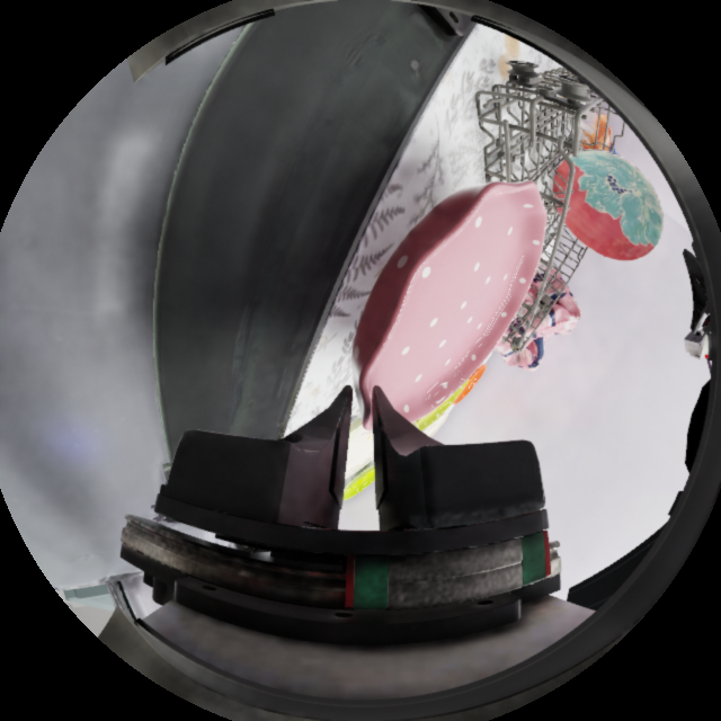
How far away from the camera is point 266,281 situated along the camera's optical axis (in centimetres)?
14.6

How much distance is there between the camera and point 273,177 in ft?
0.35

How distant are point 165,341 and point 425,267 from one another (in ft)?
0.47

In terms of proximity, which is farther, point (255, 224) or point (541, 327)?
point (541, 327)

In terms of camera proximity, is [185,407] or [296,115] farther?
[185,407]

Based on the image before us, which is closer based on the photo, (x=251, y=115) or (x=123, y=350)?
(x=251, y=115)

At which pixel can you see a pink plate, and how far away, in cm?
[399, 336], 13.9 cm

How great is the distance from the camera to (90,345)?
8.9 centimetres

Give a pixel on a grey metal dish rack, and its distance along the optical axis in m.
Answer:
(542, 300), 0.456 m

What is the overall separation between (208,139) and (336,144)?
0.07 meters

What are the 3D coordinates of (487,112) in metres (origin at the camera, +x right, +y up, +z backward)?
(0.109, 0.215, -0.136)

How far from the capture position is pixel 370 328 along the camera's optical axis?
110mm

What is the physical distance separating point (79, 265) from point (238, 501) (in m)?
0.14

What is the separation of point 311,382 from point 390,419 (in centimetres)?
15.6

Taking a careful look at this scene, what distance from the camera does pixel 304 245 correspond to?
0.484 ft

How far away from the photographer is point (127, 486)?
0.15 m

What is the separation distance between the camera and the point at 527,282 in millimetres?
197

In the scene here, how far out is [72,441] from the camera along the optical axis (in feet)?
0.32

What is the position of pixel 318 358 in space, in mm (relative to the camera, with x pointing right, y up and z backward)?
(-37, 1, -226)
